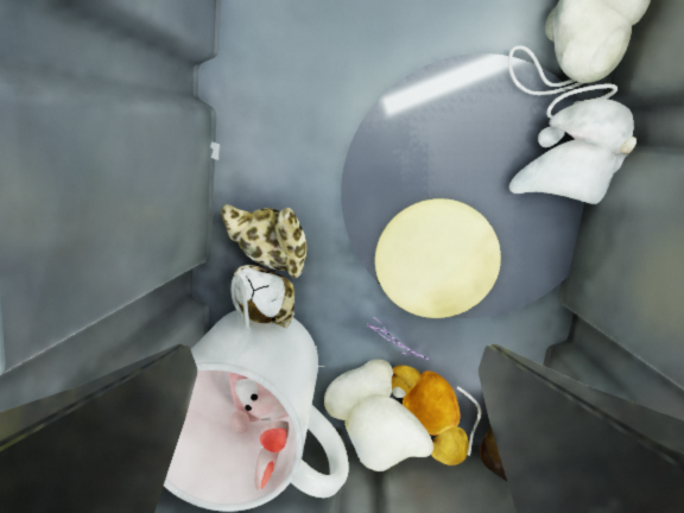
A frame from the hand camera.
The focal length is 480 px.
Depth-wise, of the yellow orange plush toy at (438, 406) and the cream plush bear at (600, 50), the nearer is the cream plush bear.
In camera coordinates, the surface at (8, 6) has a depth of 0.142 meters.
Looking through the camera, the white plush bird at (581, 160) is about 0.235 meters away.
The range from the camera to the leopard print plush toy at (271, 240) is 0.262 meters.
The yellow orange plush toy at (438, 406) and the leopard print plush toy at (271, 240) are 0.135 meters apart.
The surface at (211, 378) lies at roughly 0.304 meters from the camera.
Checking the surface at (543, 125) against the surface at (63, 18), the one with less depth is the surface at (63, 18).
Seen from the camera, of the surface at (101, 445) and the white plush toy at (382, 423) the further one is the white plush toy at (382, 423).
